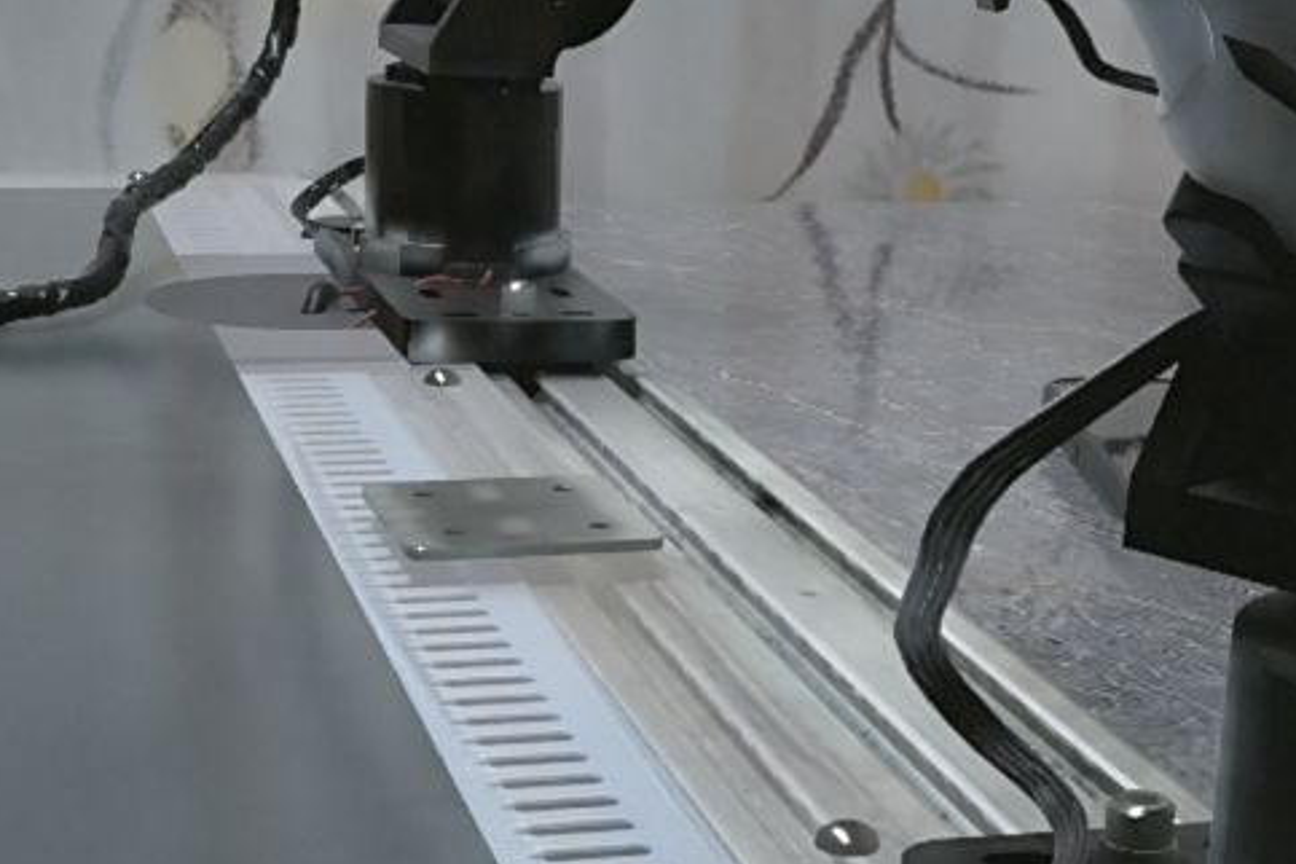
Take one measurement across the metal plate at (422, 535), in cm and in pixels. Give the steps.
Physical span ≈ 6.0 cm
Opposite edges: (378, 522), (640, 512)
Span in the image = √((640 - 378)² + (522 - 512)²) = 262 px
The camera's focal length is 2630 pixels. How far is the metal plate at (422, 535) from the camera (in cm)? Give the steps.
Distance from the camera = focal length · physical span / span in the image = 2630 · 6.0 / 262 = 60.2 cm
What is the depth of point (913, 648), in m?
0.39
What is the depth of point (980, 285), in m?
0.99
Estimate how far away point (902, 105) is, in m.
1.24
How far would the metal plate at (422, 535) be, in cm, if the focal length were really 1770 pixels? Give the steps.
Distance from the camera = focal length · physical span / span in the image = 1770 · 6.0 / 262 = 40.5 cm
